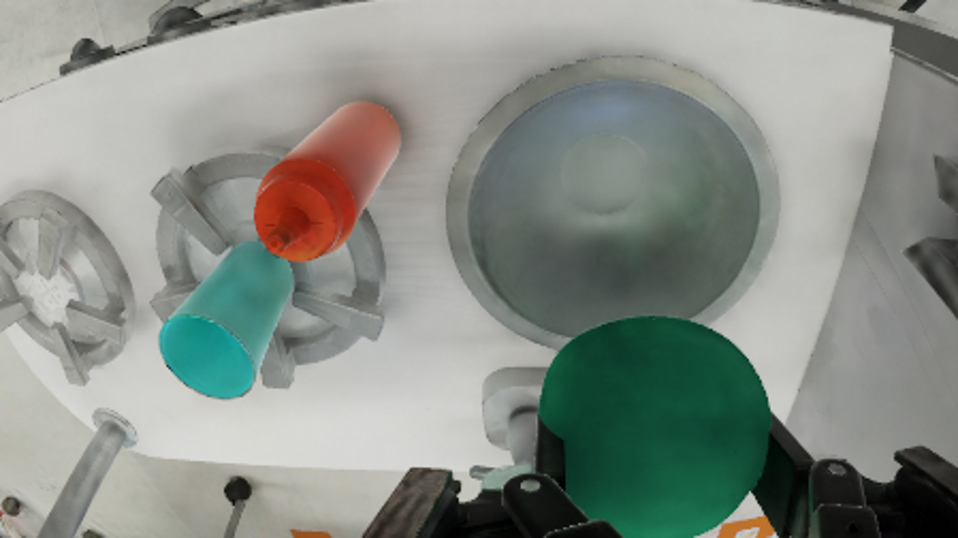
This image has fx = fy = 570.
hmm, the teal cup at (214, 346)... left of my hand or right? Answer: left
Where do I need to move, side to side and up and down, to be pointing at the red ketchup bottle at (297, 191)? (in cm) Positive means left and down. Answer: (10.6, -7.2)
How much higher or lower than the tool line is the toy sink bowl at (626, 159), as seen by the wrist camera? (in cm) Use signs: + is down. Answer: -8.1
How far forward along the gripper's axis does the red ketchup bottle at (297, 191) sit relative to the gripper's fingertips? (in cm) Answer: 1.3
